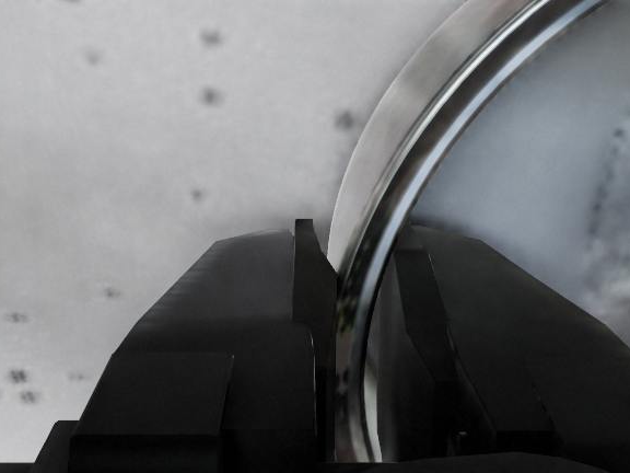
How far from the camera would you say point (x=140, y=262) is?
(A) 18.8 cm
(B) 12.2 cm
B
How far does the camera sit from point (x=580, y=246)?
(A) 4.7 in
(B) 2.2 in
A
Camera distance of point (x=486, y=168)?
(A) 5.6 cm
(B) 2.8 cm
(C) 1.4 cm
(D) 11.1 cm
D
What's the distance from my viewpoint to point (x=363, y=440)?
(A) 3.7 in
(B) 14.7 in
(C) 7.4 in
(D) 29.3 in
A
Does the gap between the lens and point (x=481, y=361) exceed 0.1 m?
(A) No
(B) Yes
A
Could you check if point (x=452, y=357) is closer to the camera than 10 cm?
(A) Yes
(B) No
A
